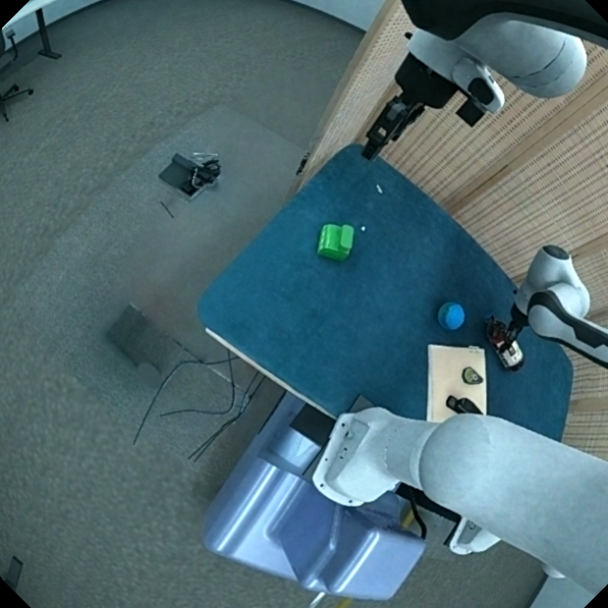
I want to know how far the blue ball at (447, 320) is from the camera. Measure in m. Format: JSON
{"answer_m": 0.622}
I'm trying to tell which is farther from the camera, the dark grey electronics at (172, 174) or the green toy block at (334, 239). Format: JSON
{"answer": "dark grey electronics"}
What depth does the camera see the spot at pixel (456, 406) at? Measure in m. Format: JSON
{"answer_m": 0.602}
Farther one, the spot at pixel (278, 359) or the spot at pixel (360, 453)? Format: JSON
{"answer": "spot at pixel (278, 359)"}
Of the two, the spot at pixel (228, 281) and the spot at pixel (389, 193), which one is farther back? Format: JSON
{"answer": "spot at pixel (389, 193)"}
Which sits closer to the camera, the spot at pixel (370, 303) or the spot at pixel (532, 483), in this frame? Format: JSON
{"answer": "spot at pixel (532, 483)"}
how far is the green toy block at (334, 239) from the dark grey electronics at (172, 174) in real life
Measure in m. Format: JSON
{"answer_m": 1.204}
